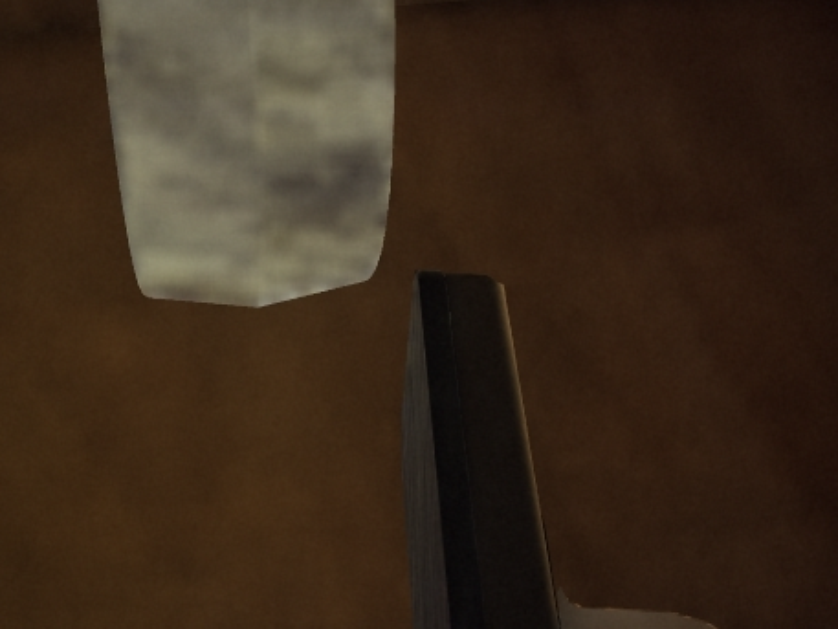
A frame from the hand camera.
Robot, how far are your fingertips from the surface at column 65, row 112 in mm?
Close to 108 millimeters.
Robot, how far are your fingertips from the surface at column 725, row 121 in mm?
Close to 115 millimeters.
